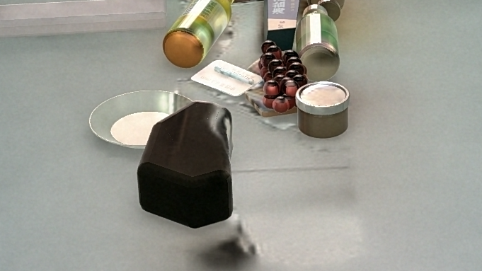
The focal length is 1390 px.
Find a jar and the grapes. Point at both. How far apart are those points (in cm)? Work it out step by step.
Jar: at (322, 110), depth: about 181.4 cm
Grapes: at (285, 83), depth: about 187.9 cm
Gap across the image: about 5.9 cm
Depth gap = 187.9 - 181.4 = 6.5 cm
Total distance = sqrt(gap across the image^2 + depth gap^2) = sqrt(5.9^2 + 6.5^2) = 8.8 cm
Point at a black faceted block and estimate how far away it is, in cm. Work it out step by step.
Pixel: (192, 152)
Edge pixels: (138, 164), (230, 164)
Size in pixels = 230 - 138 = 92 px
True size: about 11.0 cm
Distance from the camera = focal length * true size / size in pixels = 1390 * 11.0 / 92 = 166.2 cm
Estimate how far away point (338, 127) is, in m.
1.835
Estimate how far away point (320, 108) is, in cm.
181.3
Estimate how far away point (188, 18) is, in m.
2.027
